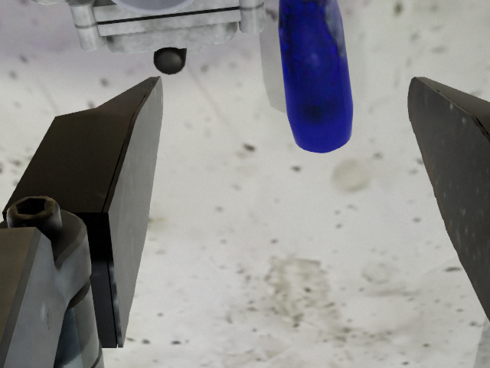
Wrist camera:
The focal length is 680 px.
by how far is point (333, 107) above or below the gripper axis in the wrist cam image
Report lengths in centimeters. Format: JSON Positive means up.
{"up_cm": -5.5}
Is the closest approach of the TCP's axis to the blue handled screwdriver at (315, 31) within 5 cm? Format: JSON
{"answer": true}
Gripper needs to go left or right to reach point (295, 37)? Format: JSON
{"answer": "right"}
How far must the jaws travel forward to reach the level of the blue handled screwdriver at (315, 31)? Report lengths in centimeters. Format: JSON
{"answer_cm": 11.4}
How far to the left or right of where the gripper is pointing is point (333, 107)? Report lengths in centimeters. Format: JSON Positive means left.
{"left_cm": -2.9}
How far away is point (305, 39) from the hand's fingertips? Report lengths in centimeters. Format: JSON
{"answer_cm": 11.9}
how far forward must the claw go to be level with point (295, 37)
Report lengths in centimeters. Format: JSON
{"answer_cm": 11.6}
